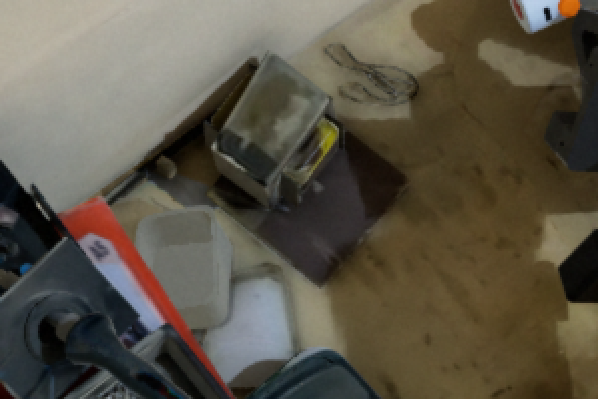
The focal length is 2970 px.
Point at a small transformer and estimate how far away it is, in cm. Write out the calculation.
Pixel: (275, 141)
Opposite edges: (236, 184), (314, 84)
Size in the image = sqrt((314 - 236)^2 + (184 - 84)^2) = 127 px
Real size ≈ 6.8 cm
Distance from the camera = focal length * real size / size in the image = 2970 * 6.8 / 127 = 159.0 cm
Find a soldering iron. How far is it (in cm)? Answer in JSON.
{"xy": [147, 381], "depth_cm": 131.1}
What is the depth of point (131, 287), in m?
1.407
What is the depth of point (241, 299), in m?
1.553
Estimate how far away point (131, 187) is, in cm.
156.4
